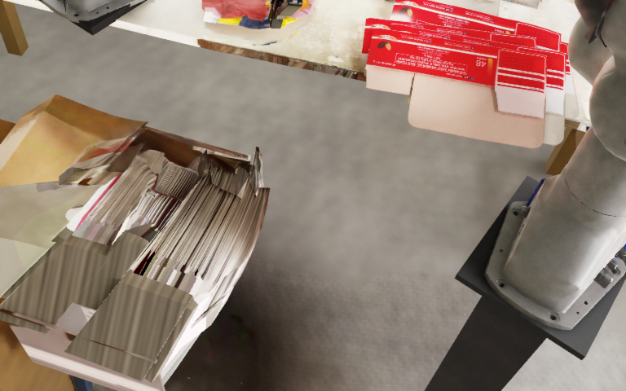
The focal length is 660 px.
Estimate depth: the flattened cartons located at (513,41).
1235 mm

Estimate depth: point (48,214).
1154 mm

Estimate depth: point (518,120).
1136 mm

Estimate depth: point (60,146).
1367 mm

